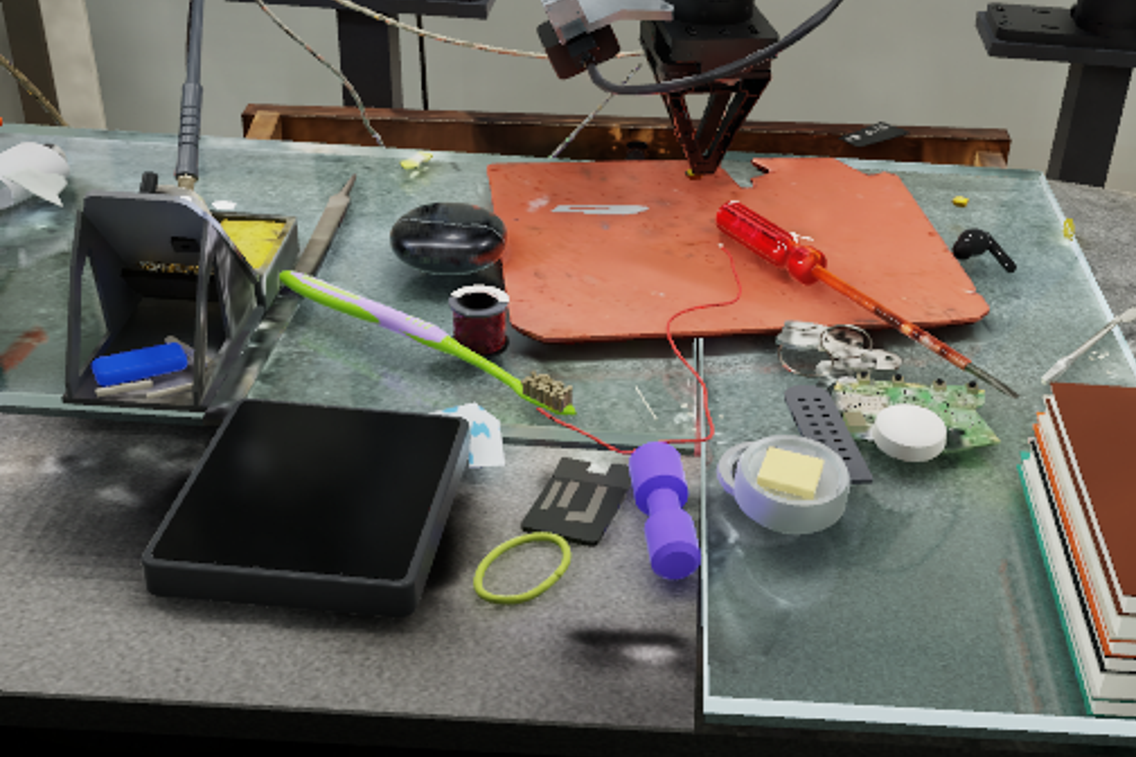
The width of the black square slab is 115 millimetres.
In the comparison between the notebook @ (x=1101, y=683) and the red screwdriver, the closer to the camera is the notebook.
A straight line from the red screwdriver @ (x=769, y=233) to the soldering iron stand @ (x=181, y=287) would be 320 millimetres long.
